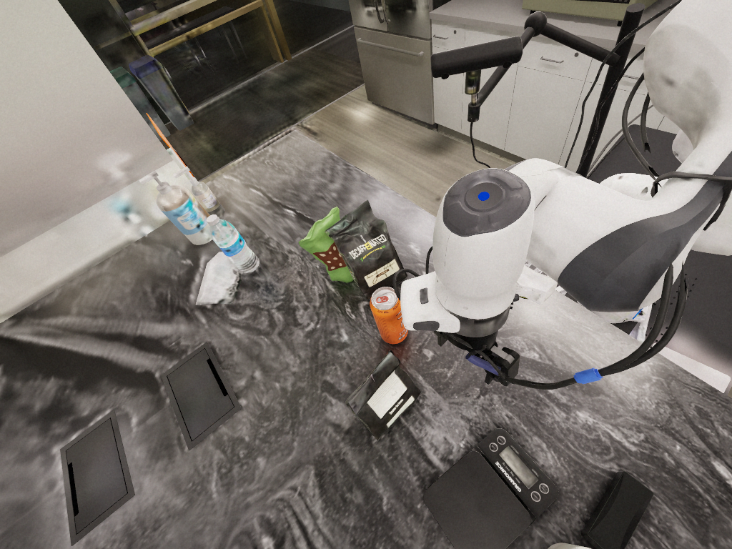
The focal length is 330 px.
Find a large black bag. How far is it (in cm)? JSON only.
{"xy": [367, 254], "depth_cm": 77.9}
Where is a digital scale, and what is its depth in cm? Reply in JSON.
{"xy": [477, 500], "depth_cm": 54.3}
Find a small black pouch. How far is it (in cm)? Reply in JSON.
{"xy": [394, 385], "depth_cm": 64.0}
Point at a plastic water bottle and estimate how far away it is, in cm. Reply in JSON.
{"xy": [242, 261], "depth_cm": 94.4}
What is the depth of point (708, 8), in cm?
29.7
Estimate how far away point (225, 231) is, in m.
0.860
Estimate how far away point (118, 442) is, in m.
0.753
